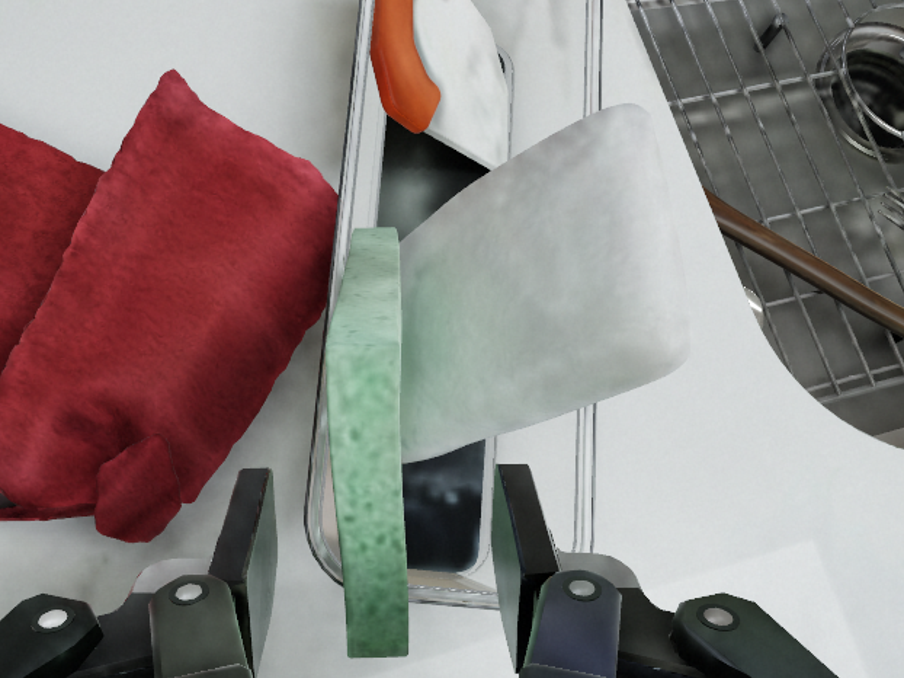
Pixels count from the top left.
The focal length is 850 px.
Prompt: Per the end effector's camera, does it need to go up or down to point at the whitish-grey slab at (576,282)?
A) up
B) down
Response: A

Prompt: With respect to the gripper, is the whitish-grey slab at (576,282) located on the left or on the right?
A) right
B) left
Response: A

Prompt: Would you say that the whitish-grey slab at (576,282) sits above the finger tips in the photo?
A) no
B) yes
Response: B

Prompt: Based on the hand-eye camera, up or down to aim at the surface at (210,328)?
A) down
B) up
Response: B

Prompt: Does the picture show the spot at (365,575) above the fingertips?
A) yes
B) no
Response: B

